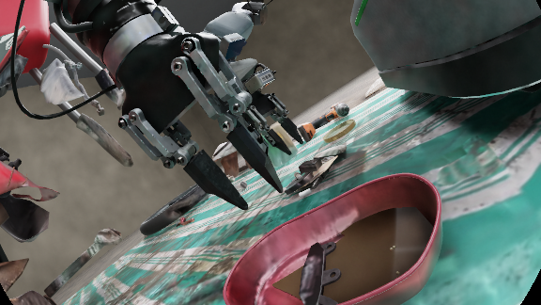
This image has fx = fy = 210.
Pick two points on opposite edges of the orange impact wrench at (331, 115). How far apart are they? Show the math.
Actual span ≈ 20.6 cm
Edges: (301, 134), (348, 105)
Span in pixels = sqrt((348 - 301)^2 + (134 - 105)^2) = 55 px
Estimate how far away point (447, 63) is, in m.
0.143
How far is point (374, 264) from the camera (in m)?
0.125
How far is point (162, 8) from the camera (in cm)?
10.8
